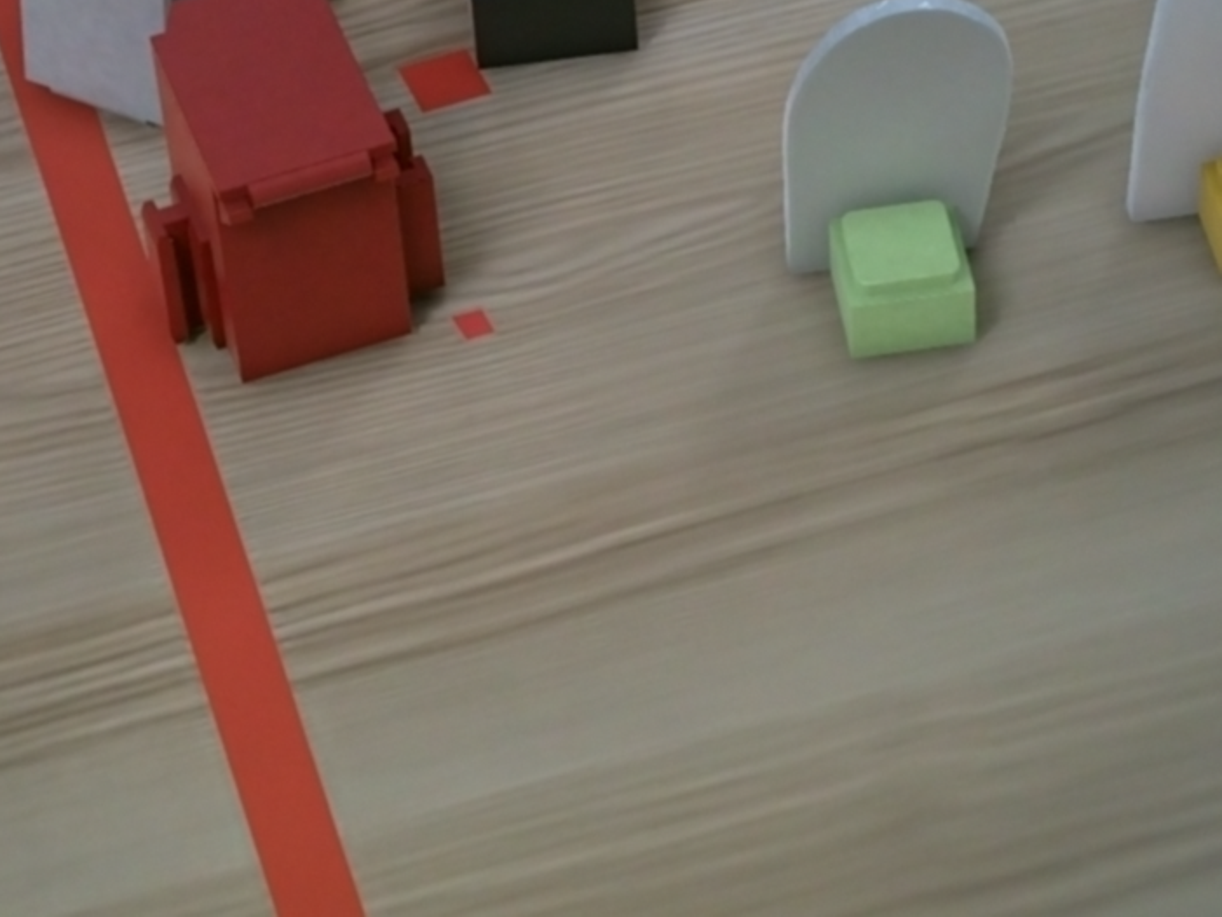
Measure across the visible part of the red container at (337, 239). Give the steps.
Real size ≈ 7.2 cm
Edges: (141, 207), (410, 130)
Size in pixels = √((410 − 141)² + (207 − 130)²) = 280 px
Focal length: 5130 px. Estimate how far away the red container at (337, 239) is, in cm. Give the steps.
Depth = focal length × real size / size in pixels = 5130 × 7.2 / 280 = 131.9 cm
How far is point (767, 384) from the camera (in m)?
1.30
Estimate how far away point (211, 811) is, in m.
1.22
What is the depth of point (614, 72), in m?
1.38
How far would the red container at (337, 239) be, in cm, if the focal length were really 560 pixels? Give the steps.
Depth = focal length × real size / size in pixels = 560 × 7.2 / 280 = 14.4 cm
